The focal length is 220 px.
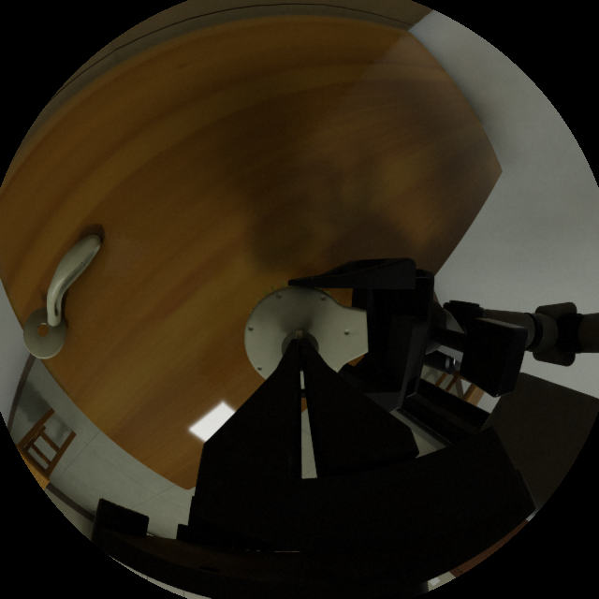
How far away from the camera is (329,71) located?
8.56 inches

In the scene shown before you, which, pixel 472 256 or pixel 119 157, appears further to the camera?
pixel 472 256

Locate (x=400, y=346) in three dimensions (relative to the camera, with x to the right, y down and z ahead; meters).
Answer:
(0.071, 0.033, 0.142)

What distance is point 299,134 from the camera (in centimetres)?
22.1

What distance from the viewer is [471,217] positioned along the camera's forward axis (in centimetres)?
35.5

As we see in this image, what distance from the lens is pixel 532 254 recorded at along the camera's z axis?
51.3cm

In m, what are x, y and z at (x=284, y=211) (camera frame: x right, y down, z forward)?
(-0.017, -0.096, 0.230)

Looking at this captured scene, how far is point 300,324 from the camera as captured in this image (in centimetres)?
12.7

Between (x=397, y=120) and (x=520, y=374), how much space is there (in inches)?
17.82

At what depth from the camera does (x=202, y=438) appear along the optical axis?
0.227 metres

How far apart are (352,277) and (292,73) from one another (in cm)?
33.2

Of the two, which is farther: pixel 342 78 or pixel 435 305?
pixel 342 78

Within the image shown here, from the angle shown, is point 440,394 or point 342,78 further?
point 440,394

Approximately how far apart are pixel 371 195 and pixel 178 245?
245mm

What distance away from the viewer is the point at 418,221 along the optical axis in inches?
11.71

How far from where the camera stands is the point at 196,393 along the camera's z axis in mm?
220

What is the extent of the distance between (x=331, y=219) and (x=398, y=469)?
25.4 cm
